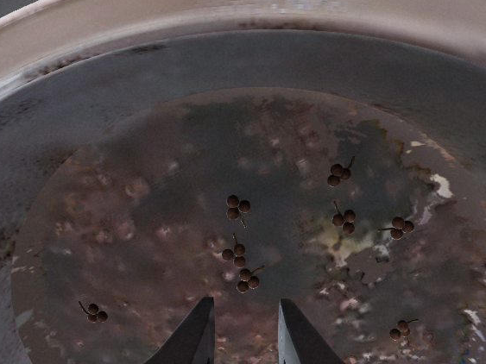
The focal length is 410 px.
left or right for point x=126, y=141
A) left
B) right
A
Range to point x=273, y=358?
A) 126 millimetres
B) 183 millimetres
C) 87 millimetres
D) 265 millimetres
B
how much do we translate the arm in the plane at right angles to the fingers to target point x=273, y=358
A) right 13 millimetres; up 69 millimetres
B) right 13 millimetres; down 69 millimetres
B
